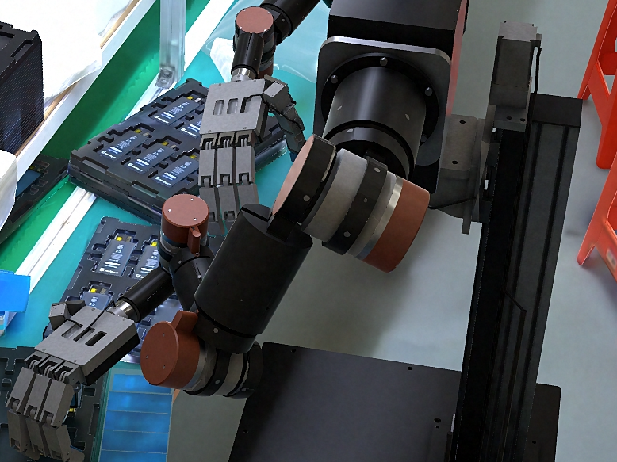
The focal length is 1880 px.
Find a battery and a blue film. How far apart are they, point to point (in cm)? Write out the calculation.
Battery: pixel (123, 250), depth: about 313.0 cm
Blue film: pixel (123, 400), depth: about 284.6 cm
Gap in the image plane: about 22.8 cm
Depth gap = 313.0 - 284.6 = 28.4 cm
Total distance = sqrt(gap in the image plane^2 + depth gap^2) = sqrt(22.8^2 + 28.4^2) = 36.4 cm
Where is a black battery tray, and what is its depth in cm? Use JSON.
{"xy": [189, 186], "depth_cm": 321.7}
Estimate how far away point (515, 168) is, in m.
2.836
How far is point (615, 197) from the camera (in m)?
4.298
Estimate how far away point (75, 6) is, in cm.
322.6
